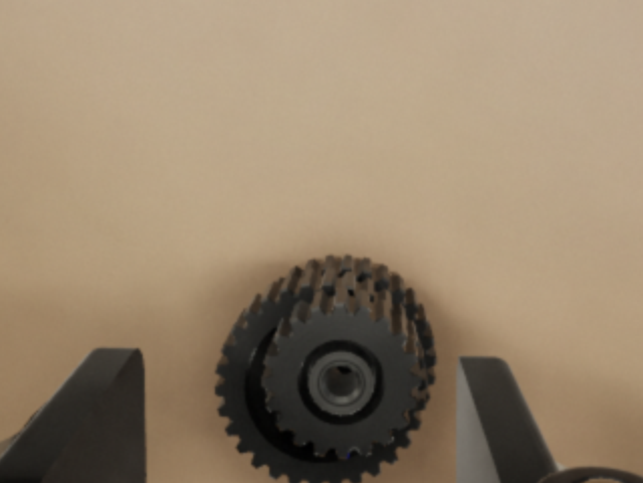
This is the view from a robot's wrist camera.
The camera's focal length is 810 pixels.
nearer item, the small black gear seen at column 310, row 335 vs the surface at column 310, row 23 = the small black gear seen at column 310, row 335
the surface at column 310, row 23 ↔ the small black gear seen at column 310, row 335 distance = 0.055 meters
range the surface at column 593, row 113 to the surface at column 362, row 190 = 0.042 meters
more distant of the surface at column 358, row 471 / the surface at column 53, row 298 = the surface at column 53, row 298
the surface at column 228, row 33 distance from lens = 0.139 meters
the surface at column 362, row 190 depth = 0.143 meters
